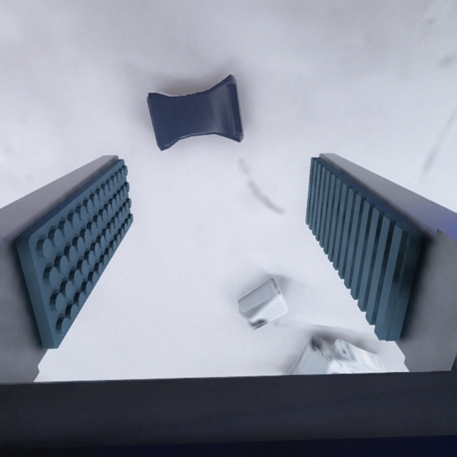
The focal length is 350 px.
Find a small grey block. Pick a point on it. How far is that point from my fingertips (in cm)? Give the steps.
Where the fingertips would meet: at (219, 189), depth ~ 11.5 cm
Small grey block: at (270, 308), depth ~ 16.3 cm
Forward = object depth - fingertip depth = 16.3 - 11.5 = 4.8 cm
Right of the fingertips ~ 2.3 cm
Down from the fingertips ~ 5.1 cm
Distance = sqrt(forward**2 + right**2 + down**2) = sqrt(4.8**2 + 2.3**2 + 5.1**2) = 7.4 cm
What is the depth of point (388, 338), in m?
0.062
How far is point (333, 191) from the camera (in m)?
0.088
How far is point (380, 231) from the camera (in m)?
0.064
